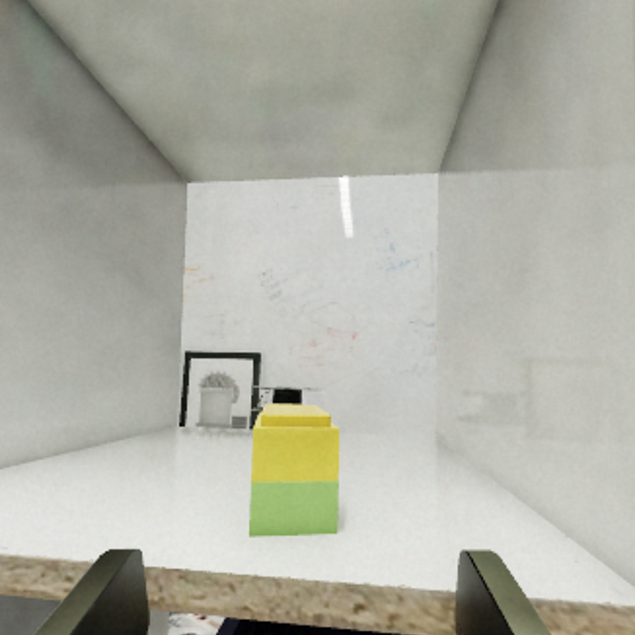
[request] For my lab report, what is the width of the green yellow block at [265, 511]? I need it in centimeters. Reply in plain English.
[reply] Width-wise, the green yellow block at [265, 511] comes in at 1.9 cm.
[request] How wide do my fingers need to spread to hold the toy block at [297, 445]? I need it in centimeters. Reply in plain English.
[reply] The toy block at [297, 445] measures 3.1 cm across.
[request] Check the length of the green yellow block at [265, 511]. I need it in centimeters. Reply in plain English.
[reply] End to end, the green yellow block at [265, 511] spans about 3.2 cm.
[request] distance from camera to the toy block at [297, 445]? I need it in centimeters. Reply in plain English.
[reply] Along the camera's viewing axis, the toy block at [297, 445] is 13.4 cm out.
